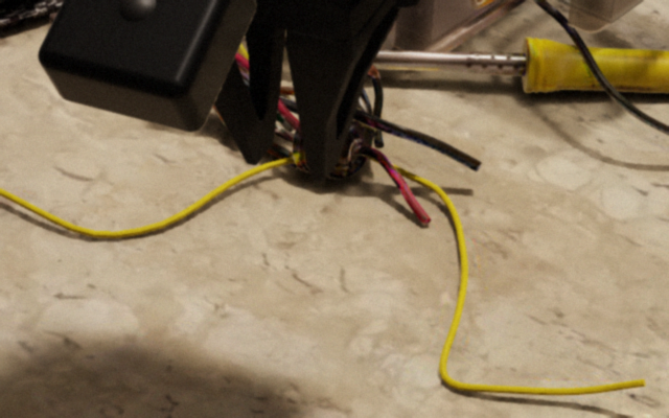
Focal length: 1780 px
The long yellow wire at (442, 369) and the yellow soldering iron at (549, 68): which one is nearer to the camera? -> the long yellow wire
Camera distance of point (295, 382)? -> 62 cm
Is point (591, 100) in front of point (313, 33), as seen from the camera? -> no
Work out how far point (25, 13) is from the camera's viewpoint. -> 80 cm
Estimate, in the real 3D scene, the distance from point (320, 293) to the yellow soldering iron at (549, 68). -> 16 cm
